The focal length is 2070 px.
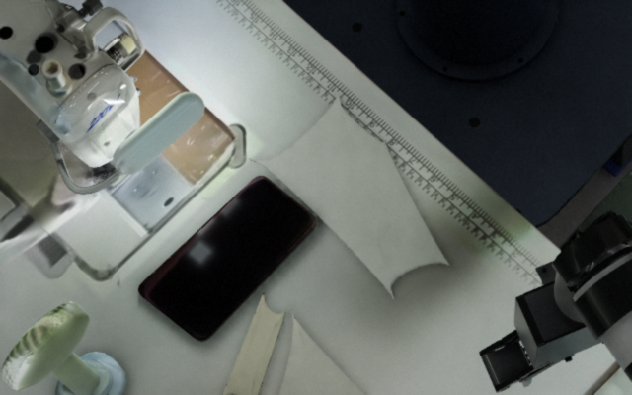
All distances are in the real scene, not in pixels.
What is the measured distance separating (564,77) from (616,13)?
10.2 centimetres

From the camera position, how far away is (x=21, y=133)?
1915 millimetres

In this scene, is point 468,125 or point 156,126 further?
point 468,125

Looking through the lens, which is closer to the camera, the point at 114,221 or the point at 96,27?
the point at 96,27

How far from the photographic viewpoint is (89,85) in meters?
1.68

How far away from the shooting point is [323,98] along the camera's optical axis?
6.207 feet

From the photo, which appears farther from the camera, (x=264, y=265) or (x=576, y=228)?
(x=576, y=228)

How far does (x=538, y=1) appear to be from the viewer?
2.37 m

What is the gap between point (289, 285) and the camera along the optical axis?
1.84 metres

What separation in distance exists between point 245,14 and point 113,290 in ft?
0.95

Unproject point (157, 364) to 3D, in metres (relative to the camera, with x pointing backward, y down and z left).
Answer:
(-1.826, 0.148, 0.140)

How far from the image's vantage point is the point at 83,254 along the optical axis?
186.8 centimetres

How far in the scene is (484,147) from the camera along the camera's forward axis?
2.40 meters

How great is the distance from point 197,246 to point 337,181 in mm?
139

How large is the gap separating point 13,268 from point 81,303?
74mm

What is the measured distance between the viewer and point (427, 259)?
1827 mm

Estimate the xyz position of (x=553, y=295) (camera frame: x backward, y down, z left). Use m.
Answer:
(-1.502, 0.071, -0.172)

